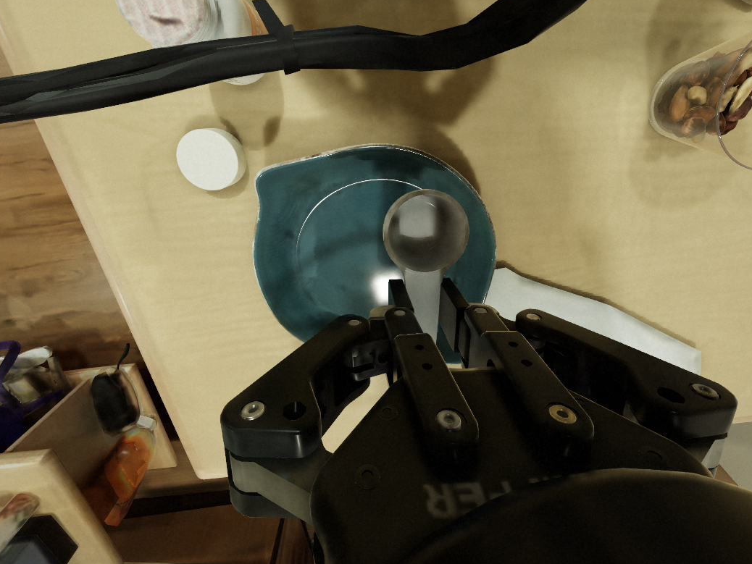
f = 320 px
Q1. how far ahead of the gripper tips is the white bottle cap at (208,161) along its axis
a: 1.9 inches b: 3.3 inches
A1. b: 3.3 inches

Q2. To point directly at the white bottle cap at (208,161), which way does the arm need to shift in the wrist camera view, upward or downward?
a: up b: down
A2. a: up

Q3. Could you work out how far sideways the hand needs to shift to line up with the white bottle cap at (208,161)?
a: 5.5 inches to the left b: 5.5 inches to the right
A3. a: 5.5 inches to the left

